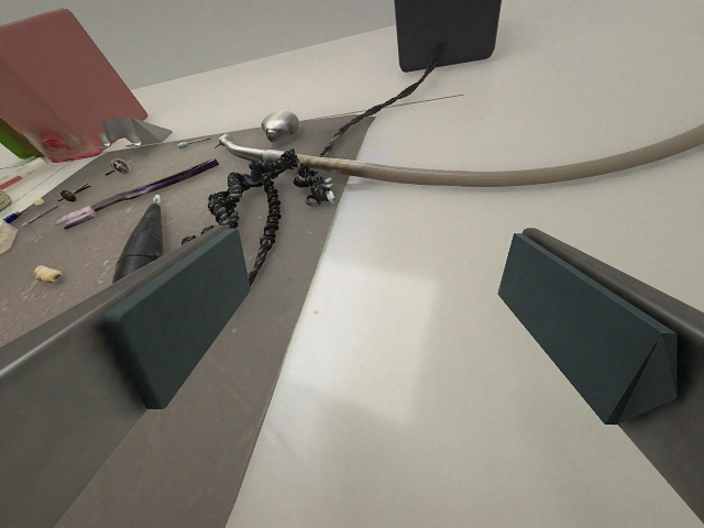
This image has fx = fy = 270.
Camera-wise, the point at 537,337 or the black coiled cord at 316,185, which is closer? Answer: The point at 537,337.
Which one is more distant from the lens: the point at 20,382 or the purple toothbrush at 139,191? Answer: The purple toothbrush at 139,191.
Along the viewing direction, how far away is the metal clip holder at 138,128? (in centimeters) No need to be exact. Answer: 41 centimeters.
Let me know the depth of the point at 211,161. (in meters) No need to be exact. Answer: 0.32 meters.
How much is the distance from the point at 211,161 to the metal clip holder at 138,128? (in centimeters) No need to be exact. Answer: 20 centimeters.
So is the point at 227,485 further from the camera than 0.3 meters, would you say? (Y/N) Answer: N.
